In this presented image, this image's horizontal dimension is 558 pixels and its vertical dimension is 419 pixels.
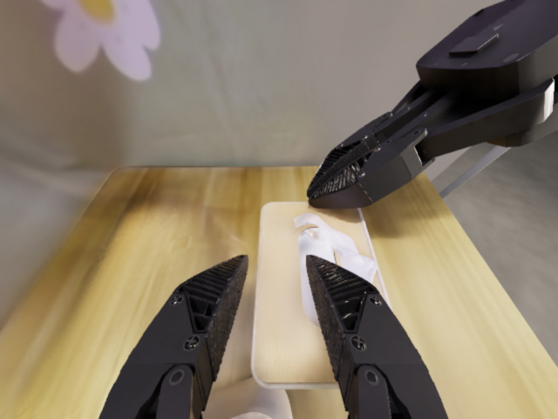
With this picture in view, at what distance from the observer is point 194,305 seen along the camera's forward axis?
3.29 inches

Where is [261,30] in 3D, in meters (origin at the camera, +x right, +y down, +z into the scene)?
(-0.022, -0.221, 0.217)

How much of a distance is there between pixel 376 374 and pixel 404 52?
0.36m

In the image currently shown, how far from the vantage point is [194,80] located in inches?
10.24

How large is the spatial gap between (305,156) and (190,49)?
270mm

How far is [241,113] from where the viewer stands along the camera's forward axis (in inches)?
12.57

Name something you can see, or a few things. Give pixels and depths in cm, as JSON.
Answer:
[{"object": "tissue box", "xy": [264, 384], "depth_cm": 10.6}, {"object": "white tissue", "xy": [350, 257], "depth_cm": 14.1}]

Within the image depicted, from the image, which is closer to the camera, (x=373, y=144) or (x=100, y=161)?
(x=373, y=144)

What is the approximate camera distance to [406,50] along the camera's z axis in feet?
0.79

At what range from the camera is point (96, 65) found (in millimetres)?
209

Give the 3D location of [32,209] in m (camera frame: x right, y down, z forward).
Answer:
(-0.312, -0.001, 0.221)

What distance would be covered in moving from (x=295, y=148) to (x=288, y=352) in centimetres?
36.3

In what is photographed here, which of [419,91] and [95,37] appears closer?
[419,91]

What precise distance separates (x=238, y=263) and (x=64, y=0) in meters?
0.29

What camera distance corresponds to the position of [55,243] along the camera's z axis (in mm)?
242

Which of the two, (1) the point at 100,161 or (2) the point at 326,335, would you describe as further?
(1) the point at 100,161

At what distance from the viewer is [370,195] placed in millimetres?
134

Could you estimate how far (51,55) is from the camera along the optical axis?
183 mm
